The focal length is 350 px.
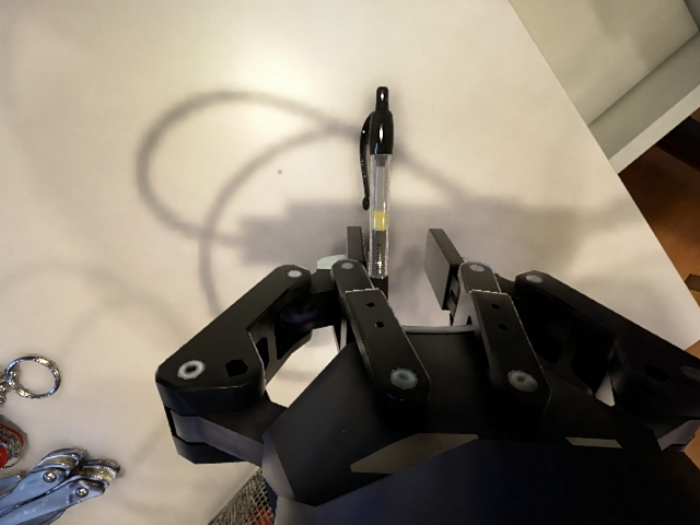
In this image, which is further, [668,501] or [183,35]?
[183,35]

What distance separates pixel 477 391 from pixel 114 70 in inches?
7.56

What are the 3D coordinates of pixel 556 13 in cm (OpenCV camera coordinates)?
(16.7, -20.1, 28.6)

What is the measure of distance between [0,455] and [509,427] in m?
0.257

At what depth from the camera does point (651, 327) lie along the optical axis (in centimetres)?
20.6

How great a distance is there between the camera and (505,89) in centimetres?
16.7

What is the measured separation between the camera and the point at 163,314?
18.8 centimetres

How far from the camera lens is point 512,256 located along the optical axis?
7.47 inches

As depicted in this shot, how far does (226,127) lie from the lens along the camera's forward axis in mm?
166

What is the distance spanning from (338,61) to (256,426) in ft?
0.501

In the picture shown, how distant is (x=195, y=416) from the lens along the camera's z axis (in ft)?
0.260

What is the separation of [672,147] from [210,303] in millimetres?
995

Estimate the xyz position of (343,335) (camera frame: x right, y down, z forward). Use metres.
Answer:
(-0.002, 0.022, 0.109)

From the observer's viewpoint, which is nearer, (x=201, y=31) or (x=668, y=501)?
(x=668, y=501)

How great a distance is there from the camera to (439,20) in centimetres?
15.9

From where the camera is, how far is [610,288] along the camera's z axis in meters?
0.198
